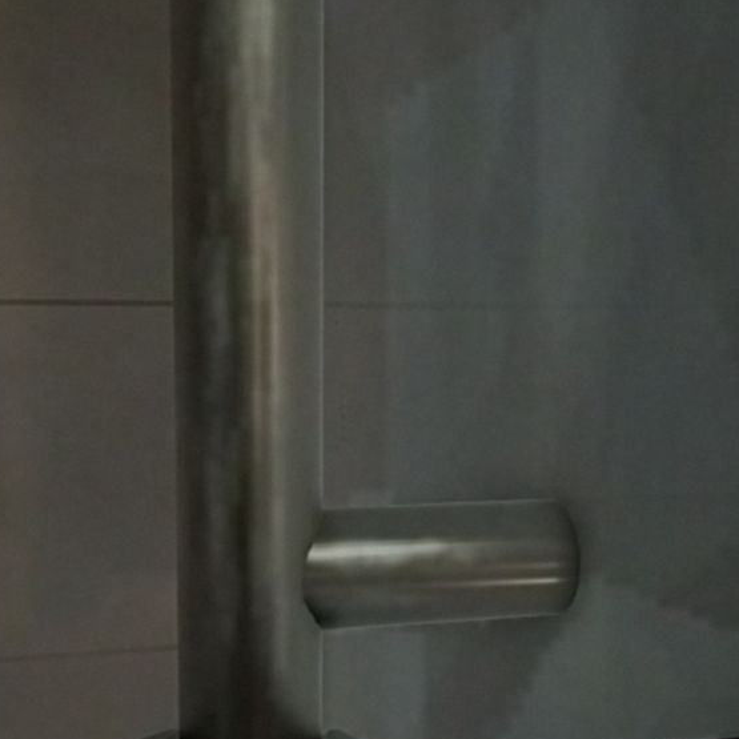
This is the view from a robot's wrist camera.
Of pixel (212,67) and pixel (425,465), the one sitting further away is pixel (425,465).
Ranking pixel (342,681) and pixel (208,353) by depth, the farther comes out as pixel (342,681).
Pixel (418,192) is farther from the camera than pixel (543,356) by 3 cm.
